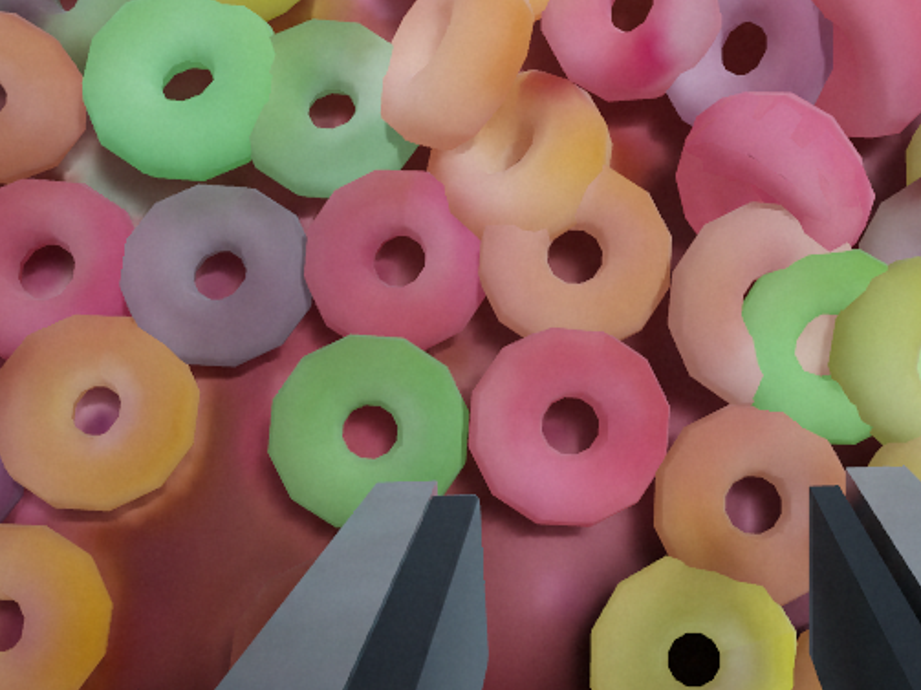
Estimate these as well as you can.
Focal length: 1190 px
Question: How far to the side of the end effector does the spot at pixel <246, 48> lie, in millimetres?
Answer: 36 millimetres left

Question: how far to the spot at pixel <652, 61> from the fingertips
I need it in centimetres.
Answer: about 5.2 centimetres

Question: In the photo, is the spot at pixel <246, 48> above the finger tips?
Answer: yes

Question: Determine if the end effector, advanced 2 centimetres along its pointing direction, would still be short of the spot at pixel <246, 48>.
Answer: yes

